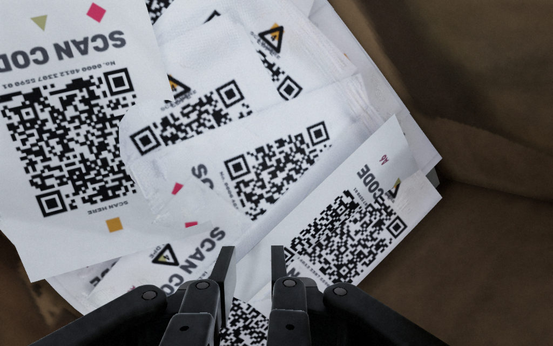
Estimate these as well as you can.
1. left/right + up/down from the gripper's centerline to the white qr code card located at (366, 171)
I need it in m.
Right by 0.069 meters and up by 0.043 meters
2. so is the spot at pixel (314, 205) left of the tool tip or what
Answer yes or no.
No
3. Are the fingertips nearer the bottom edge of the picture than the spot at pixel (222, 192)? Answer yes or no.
Yes
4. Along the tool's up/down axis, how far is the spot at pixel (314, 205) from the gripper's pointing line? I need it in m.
Up by 0.024 meters
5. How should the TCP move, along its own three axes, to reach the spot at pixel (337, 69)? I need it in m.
Right by 0.051 meters, up by 0.106 meters and forward by 0.045 meters
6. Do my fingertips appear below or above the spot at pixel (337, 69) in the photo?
Below
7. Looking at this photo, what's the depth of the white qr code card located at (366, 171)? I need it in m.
About 0.189 meters
